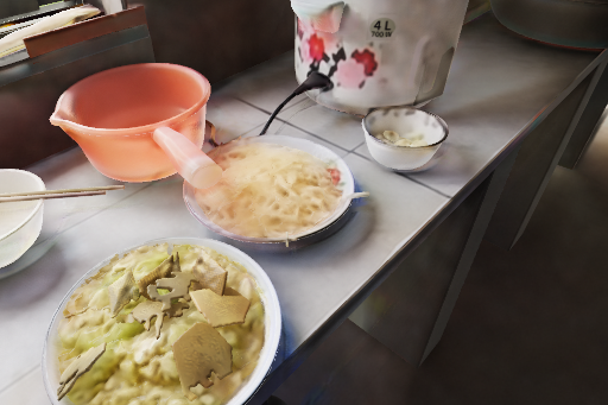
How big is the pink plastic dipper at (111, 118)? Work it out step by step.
True size: about 17.4 cm
Edge pixels: (53, 113), (204, 127)
Apparent size = sqrt((204 - 53)^2 + (127 - 113)^2) = 152 px
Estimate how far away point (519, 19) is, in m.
0.80
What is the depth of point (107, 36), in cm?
56.7
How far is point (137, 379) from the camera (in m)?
0.30
